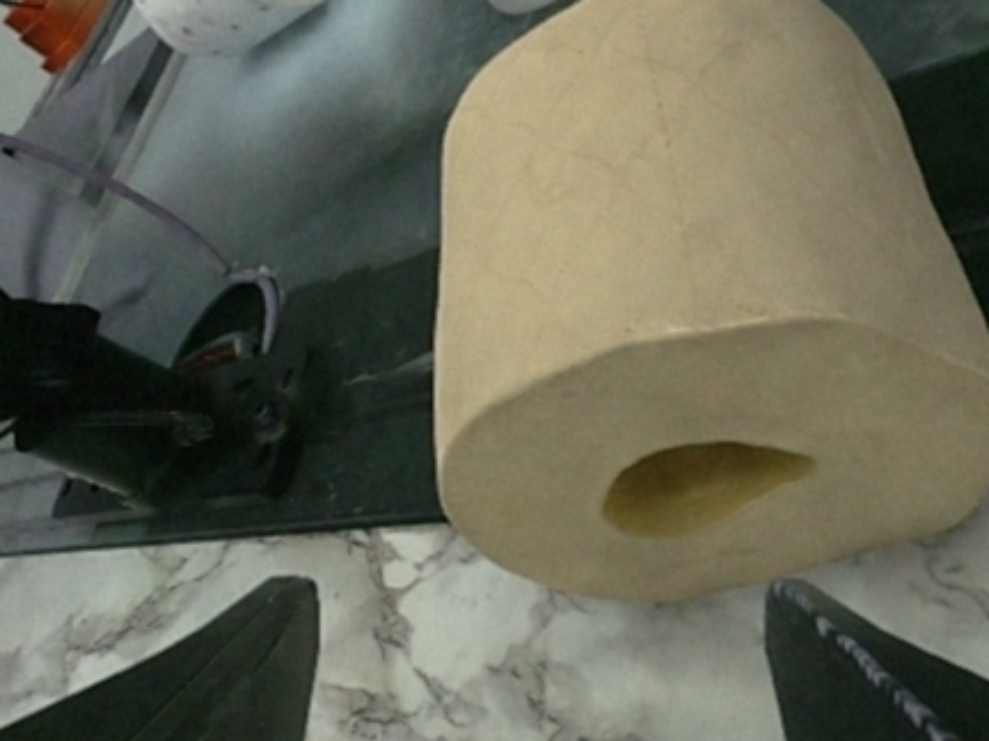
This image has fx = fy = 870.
Which way should you move, and how far in each direction, so you point directly at the beige paper towel roll at x=710, y=415, in mm? Answer: Right: 33 millimeters, up: 37 millimeters
In the wrist cam view, is pixel x=605, y=211 up or down from where the gripper points, and by how much, in mm? Answer: Up: 74 millimeters
Is the separation between pixel x=827, y=550 and the tool tip below 60 millimeters? (Y/N) Answer: N
What's the camera's distance to the beige paper towel roll at x=710, y=415, in mm? Answer: 158 millimeters
I need to line up with pixel x=605, y=211. How far sideways, in mm? Answer: Right: 14 millimeters
What depth does the camera see pixel x=605, y=211 at, in mm? Answer: 161 millimeters
